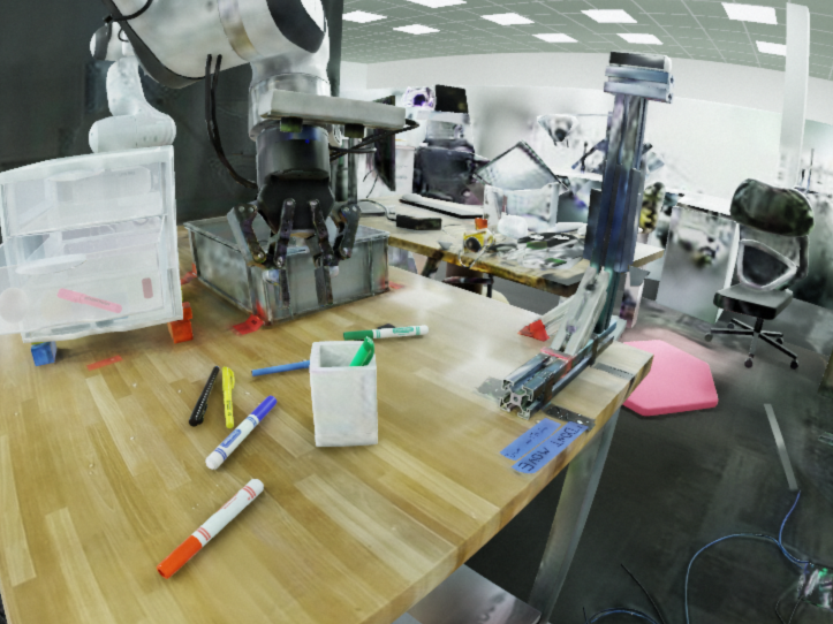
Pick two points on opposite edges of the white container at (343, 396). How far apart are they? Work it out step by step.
Actual span: about 11.7 cm
Opposite edges: (342, 340), (344, 446)
Span in the image = sqrt((344 - 342)^2 + (446 - 340)^2) = 106 px
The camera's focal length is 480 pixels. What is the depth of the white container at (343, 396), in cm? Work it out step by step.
Depth = focal length * actual span / span in the image = 480 * 11.7 / 106 = 53.0 cm
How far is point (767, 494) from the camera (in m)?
1.383
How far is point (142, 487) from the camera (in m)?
0.402
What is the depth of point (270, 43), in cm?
36.6
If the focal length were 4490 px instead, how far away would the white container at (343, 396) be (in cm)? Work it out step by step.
Depth = focal length * actual span / span in the image = 4490 * 11.7 / 106 = 495.6 cm
